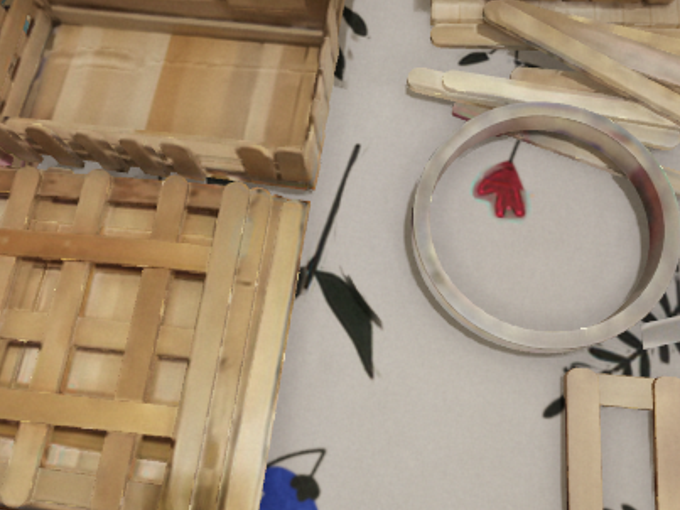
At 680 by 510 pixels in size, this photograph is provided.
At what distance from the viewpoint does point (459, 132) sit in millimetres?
194

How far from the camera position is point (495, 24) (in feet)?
0.694

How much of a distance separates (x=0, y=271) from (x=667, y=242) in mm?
209

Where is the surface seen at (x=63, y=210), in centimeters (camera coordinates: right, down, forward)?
(-9.5, -1.5, 20.0)

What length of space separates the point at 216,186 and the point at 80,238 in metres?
0.047

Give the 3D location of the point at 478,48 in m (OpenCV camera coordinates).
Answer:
(0.050, -0.076, 0.219)

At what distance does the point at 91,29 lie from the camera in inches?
8.78

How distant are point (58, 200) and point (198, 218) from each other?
0.051 m

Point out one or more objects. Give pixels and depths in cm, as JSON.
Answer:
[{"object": "light wooden stick lattice panel", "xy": [582, 465], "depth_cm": 16.9}, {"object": "white tape roll", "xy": [655, 200], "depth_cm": 18.7}]

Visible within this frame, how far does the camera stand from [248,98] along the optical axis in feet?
0.689

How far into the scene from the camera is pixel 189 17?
21.1 cm

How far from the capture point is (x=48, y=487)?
0.168 m

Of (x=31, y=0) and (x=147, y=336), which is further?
(x=31, y=0)

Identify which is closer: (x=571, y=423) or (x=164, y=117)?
(x=571, y=423)

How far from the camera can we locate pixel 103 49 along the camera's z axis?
0.220 m

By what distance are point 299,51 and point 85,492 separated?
6.37 inches

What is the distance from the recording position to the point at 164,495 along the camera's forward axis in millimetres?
163
